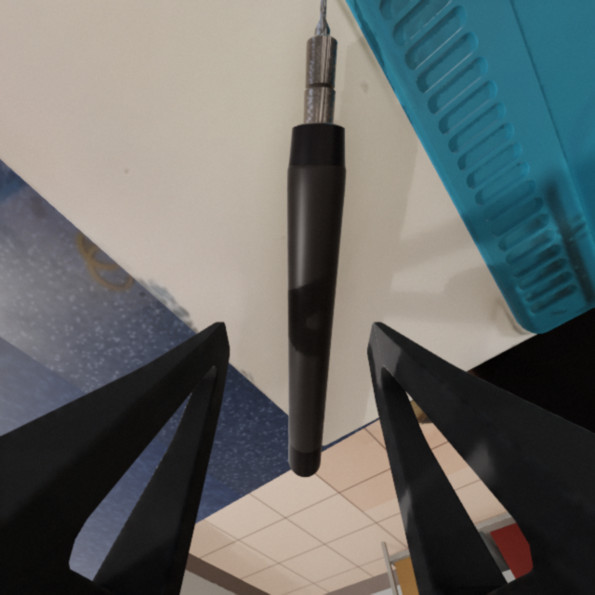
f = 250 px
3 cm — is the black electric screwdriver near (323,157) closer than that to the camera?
no
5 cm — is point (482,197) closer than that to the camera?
no
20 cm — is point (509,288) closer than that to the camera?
yes
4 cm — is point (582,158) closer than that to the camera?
no
